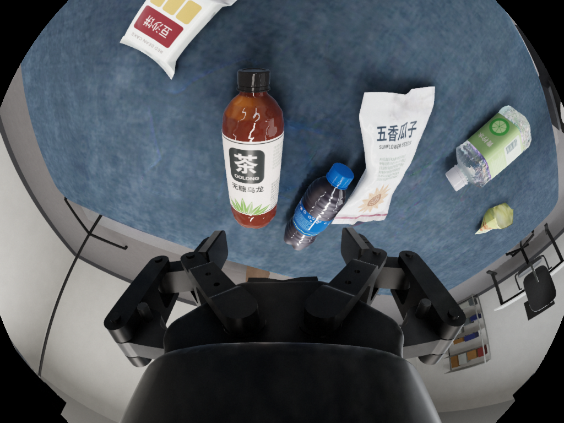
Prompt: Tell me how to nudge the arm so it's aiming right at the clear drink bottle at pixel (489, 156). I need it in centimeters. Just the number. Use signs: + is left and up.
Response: [-27, +8]

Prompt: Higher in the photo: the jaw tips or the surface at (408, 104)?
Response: the surface at (408, 104)

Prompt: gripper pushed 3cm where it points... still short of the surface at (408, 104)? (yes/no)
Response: yes

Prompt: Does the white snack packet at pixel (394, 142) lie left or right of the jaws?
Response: right

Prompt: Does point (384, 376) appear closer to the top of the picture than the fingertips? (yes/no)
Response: no

